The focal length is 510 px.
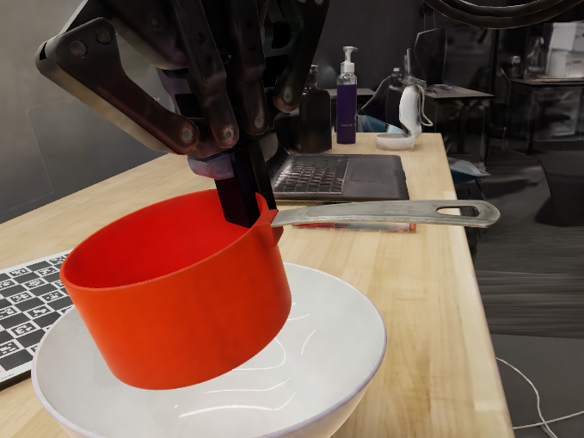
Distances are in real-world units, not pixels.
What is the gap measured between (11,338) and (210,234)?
0.764 feet

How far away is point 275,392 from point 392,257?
0.861ft

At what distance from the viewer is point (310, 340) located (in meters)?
0.316

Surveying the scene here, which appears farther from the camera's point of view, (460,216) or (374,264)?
(374,264)

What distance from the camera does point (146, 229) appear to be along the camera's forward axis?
0.249 metres

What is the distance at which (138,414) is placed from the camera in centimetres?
28.3

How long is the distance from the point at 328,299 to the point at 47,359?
159mm

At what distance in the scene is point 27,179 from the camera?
0.939 m

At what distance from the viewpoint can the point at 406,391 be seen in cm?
32.9

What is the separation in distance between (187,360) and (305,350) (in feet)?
0.459

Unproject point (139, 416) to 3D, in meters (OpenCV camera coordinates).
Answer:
(-0.085, 0.110, 0.283)

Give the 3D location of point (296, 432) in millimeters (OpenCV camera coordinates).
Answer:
(2, 80, 193)

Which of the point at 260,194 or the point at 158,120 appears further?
the point at 260,194

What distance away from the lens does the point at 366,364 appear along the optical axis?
0.259m

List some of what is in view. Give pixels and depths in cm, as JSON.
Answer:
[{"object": "red measuring cup", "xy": [157, 271], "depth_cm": 25.6}, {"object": "purple pump bottle", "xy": [342, 106], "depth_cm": 115.5}]

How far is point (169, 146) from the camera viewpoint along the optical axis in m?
0.191

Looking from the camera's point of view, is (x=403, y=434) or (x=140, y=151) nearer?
(x=403, y=434)

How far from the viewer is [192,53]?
0.187 meters
